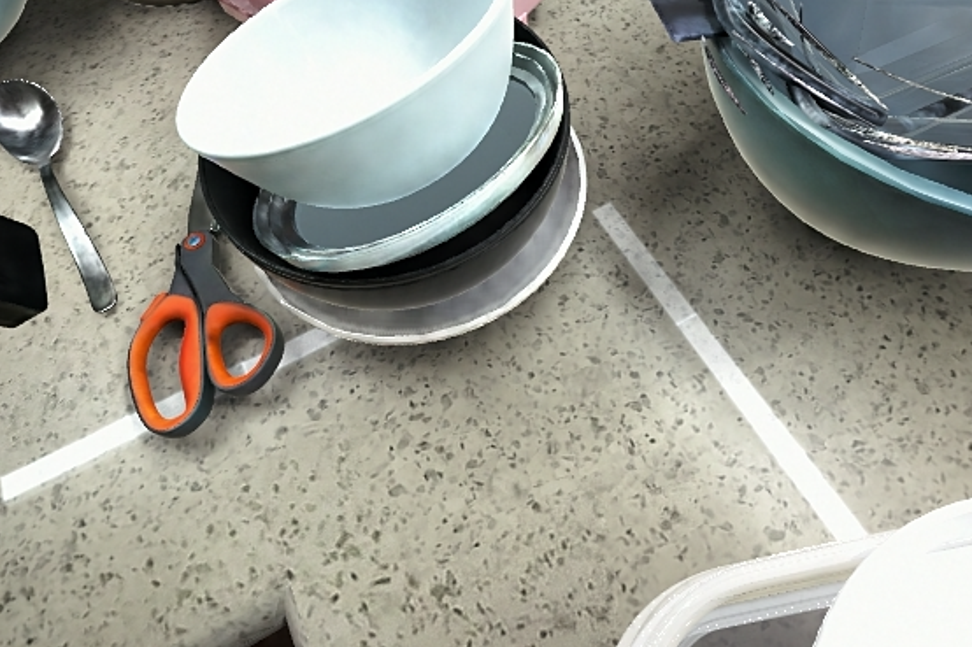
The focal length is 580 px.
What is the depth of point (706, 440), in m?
0.27
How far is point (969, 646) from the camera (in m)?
0.16
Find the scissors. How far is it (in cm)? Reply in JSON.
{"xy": [192, 304], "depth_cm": 29.7}
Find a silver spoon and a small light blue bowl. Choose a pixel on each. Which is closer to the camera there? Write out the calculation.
Silver spoon: pixel (18, 106), depth ≈ 37.4 cm
Small light blue bowl: pixel (304, 114), depth ≈ 29.2 cm
Comparison: 29.2 < 37.4
Closer to the camera: small light blue bowl
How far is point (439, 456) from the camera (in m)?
0.27
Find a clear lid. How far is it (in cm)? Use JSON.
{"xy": [955, 25], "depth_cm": 24.5}
